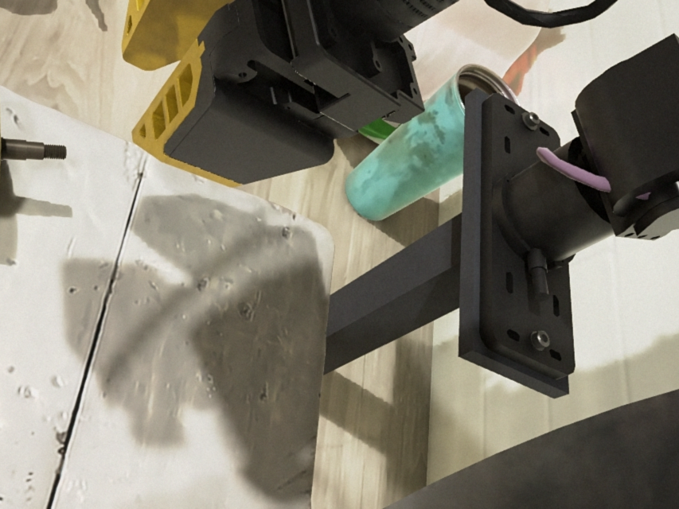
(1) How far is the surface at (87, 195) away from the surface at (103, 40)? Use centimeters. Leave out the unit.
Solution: 47.3
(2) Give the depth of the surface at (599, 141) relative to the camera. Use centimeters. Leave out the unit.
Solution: 40.7
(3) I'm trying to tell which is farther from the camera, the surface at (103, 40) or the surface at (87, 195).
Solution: surface at (103, 40)
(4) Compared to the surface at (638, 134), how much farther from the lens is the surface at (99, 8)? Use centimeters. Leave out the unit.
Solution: 39.1
